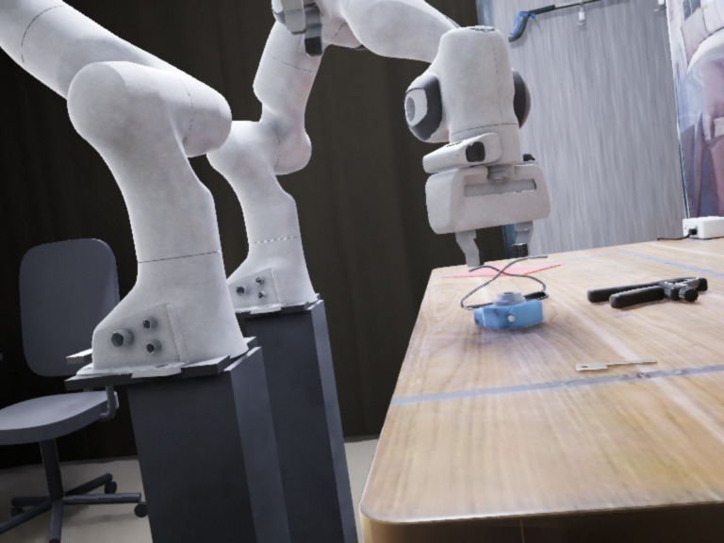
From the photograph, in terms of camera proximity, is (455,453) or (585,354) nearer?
(455,453)

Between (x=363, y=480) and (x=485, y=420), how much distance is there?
2.228 metres

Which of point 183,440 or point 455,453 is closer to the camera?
point 455,453

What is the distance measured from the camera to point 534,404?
0.500 m

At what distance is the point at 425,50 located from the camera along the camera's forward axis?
39.64 inches

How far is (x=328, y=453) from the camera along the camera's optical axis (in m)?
1.323

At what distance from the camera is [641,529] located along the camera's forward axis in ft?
1.058

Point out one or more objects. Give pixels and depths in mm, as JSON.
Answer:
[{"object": "key", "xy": [584, 367], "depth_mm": 581}, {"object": "white box", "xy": [695, 228], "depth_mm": 1594}, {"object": "glasses", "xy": [538, 296], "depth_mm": 1002}, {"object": "black grip trainer", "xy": [700, 285], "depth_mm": 869}]

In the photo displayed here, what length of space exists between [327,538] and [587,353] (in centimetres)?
90.1

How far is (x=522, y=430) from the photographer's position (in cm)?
44.9

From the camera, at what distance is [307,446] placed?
4.353 ft

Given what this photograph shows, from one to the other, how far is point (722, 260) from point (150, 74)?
100.6cm

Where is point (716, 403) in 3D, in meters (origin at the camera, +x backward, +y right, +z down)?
(-0.448, 0.247, 0.092)

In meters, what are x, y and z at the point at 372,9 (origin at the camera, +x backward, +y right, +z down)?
(-0.976, 0.016, -0.396)

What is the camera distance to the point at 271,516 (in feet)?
2.933

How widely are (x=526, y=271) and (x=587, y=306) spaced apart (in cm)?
48.2

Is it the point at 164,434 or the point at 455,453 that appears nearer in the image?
the point at 455,453

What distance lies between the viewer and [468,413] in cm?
50.2
